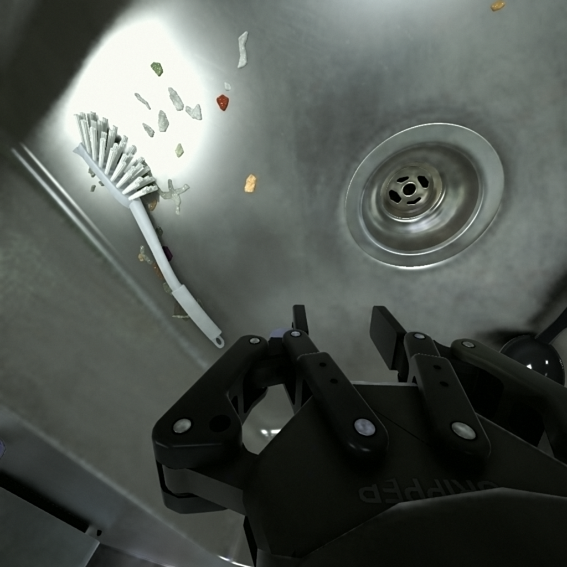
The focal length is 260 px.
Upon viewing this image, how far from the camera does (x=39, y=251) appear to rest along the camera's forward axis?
0.833 ft

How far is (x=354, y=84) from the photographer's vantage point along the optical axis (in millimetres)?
175

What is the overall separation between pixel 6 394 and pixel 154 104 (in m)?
0.257

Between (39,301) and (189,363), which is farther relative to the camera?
(189,363)

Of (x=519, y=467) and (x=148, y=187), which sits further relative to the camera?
(x=148, y=187)

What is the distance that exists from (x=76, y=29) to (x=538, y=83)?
1.020 ft

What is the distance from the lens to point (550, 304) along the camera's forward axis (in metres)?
0.221

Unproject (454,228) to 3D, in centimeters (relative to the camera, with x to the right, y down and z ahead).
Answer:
(14.4, -4.6, 22.1)

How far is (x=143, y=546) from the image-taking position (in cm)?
42.3

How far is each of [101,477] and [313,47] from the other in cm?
38.7

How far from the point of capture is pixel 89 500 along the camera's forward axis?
0.318 meters

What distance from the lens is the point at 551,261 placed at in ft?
0.669

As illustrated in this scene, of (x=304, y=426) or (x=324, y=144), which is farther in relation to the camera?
(x=324, y=144)

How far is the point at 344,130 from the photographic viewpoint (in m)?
0.191

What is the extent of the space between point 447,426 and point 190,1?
0.857 ft

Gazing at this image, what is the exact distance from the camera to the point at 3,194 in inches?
9.59

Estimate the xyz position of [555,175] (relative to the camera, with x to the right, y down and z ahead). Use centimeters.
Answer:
(18.2, -7.2, 17.6)
